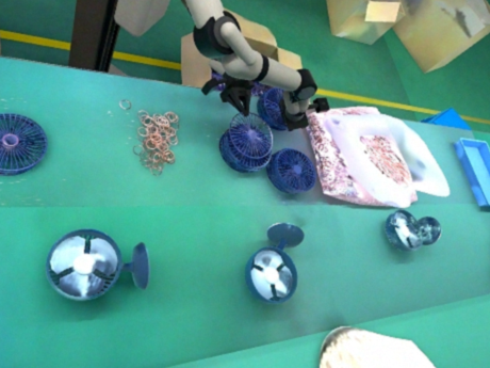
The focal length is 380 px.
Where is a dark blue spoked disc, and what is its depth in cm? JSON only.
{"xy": [248, 129], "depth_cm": 109.0}
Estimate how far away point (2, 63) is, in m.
0.915
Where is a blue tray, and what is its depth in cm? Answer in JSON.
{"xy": [483, 176], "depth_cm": 176.4}
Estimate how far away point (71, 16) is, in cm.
192.1
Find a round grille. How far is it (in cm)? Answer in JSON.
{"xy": [15, 139], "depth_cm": 84.1}
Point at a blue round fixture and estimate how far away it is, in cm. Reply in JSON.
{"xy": [82, 283], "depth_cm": 76.4}
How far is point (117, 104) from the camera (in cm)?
101.8
